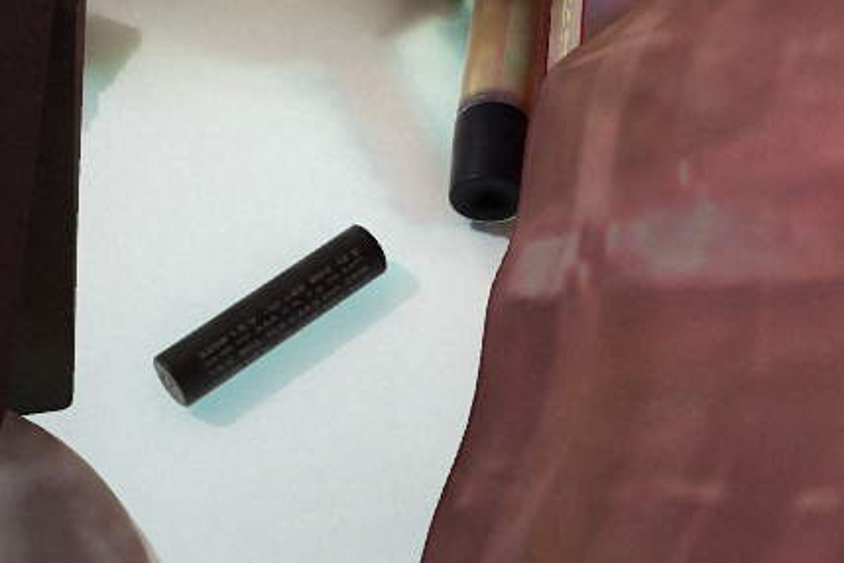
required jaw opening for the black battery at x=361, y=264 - 1.0 cm
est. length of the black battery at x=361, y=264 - 4.5 cm
